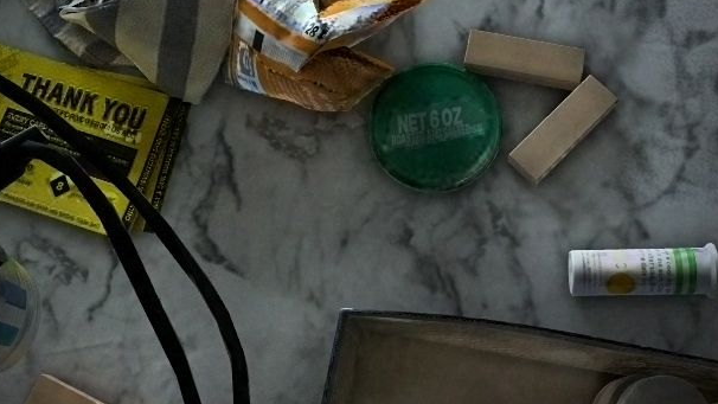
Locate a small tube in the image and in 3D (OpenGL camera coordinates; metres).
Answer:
[667, 275], at (0.185, -0.044, -0.615)

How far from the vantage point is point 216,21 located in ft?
2.149

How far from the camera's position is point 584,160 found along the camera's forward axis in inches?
26.15

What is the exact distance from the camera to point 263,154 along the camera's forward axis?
26.84 inches

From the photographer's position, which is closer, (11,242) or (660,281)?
(660,281)

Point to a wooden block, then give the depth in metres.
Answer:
[492,51], 0.669 metres

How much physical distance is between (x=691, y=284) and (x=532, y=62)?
0.565 feet

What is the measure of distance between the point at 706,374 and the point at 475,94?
0.229 m

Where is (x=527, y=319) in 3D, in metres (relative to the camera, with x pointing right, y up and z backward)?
(0.106, -0.074, -0.644)

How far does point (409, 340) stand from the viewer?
64.4 centimetres

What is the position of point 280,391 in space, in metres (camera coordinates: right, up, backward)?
(-0.049, -0.119, -0.646)

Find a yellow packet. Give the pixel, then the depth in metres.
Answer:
[156,191], 0.679 metres

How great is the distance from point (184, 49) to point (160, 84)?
0.039m

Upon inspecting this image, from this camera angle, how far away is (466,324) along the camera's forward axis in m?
0.547

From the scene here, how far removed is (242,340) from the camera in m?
0.655

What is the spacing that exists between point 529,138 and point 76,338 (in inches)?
12.52

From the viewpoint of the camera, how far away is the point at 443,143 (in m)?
0.667

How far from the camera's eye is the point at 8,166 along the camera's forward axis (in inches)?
10.68

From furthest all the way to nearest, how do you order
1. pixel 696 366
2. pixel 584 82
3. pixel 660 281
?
pixel 584 82
pixel 660 281
pixel 696 366

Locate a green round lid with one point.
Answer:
[420, 116]

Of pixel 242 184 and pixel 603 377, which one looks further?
pixel 242 184

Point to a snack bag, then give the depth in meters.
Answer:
(271, 38), 0.623 meters
